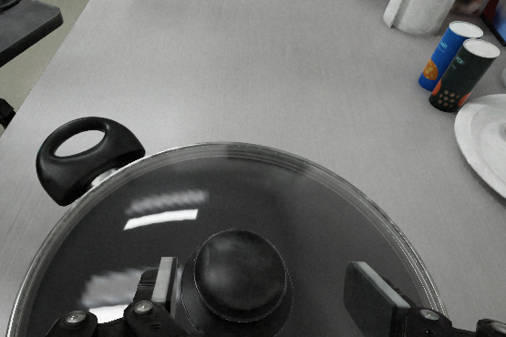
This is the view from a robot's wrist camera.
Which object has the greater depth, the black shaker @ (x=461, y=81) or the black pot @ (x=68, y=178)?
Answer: black shaker
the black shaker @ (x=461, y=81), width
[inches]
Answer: 1.6
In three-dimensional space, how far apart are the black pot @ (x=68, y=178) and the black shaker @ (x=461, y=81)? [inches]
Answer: 18.6
